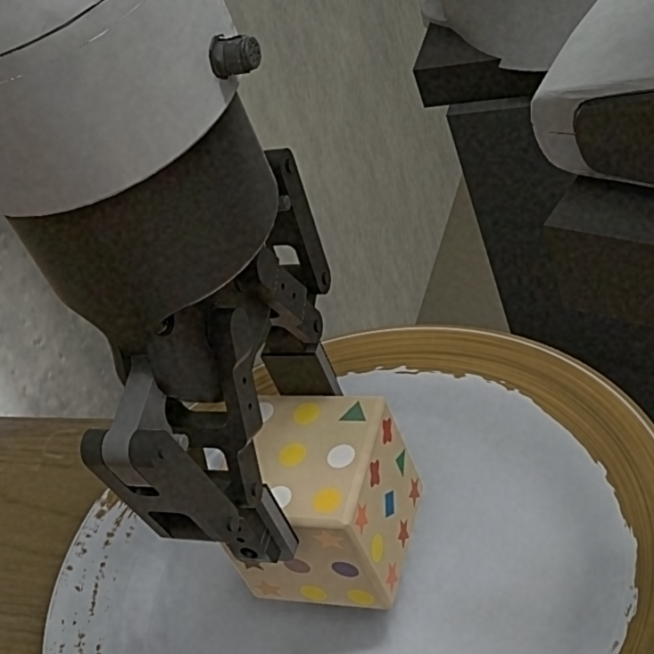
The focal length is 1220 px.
What's nearer the camera in this picture, the spot at (150, 499) or the spot at (310, 338)? the spot at (150, 499)
I'd like the distance from the camera to the spot at (528, 588). Report lengths in mm. Say it as you would aloud. four hundred sixty-five millimetres
When you look at this picture and think about how far things are from the camera, which would you say is nearer, the spot at (14, 142) or the spot at (227, 511)? the spot at (14, 142)
does the spot at (211, 287) sit closer to the lens than the spot at (286, 589) does yes
